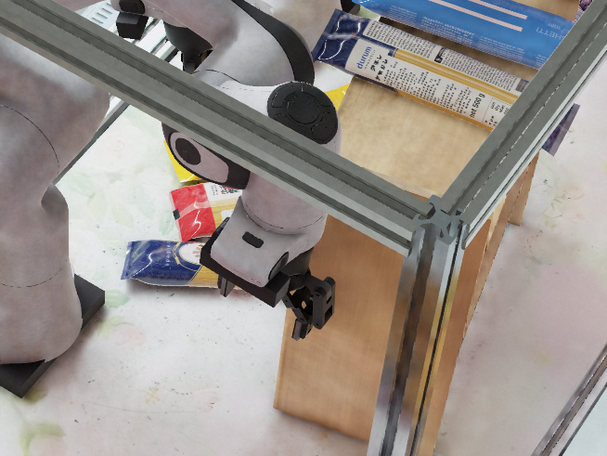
Question: In this photo, does the surface at [577, 220] lie less than 2m from the point the shot was taken from?
Answer: No

Question: Report the point-to-point distance between the blue pasta packet at [482, 25] and the surface at [89, 319]. [meters]
Answer: The actual distance between the blue pasta packet at [482, 25] and the surface at [89, 319] is close to 0.63m.

Question: Is the camera more than 2m away from the surface at [89, 319]?
Answer: Yes

Question: Tell me how far it is between the surface at [577, 220] and the surface at [326, 393]. [meters]
Answer: As the crow flies, the surface at [577, 220] to the surface at [326, 393] is 0.48m.

Question: Let me know the depth of the surface at [413, 319]. [meters]
Answer: The scene depth at the surface at [413, 319] is 1.60m.

Question: Depth estimate for the blue pasta packet at [482, 25], please. [meters]
Answer: The blue pasta packet at [482, 25] lies at roughly 2.36m from the camera.

Question: From this vantage point, how far off is the surface at [94, 141], in meters?
Answer: The surface at [94, 141] sits 2.83m from the camera.

